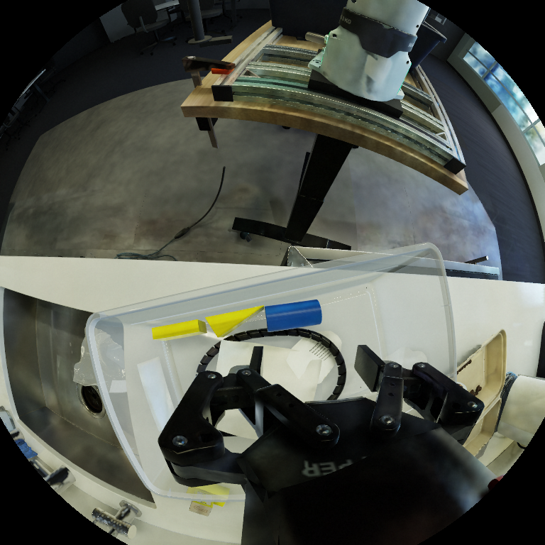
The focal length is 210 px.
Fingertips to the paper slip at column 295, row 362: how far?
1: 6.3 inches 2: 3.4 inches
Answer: 2
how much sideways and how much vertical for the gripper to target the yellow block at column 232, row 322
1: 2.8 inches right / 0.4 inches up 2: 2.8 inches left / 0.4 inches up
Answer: 2
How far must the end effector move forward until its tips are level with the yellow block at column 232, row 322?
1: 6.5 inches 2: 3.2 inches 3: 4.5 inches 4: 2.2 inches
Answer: 4
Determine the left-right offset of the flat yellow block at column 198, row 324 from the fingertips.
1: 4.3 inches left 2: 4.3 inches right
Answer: 1
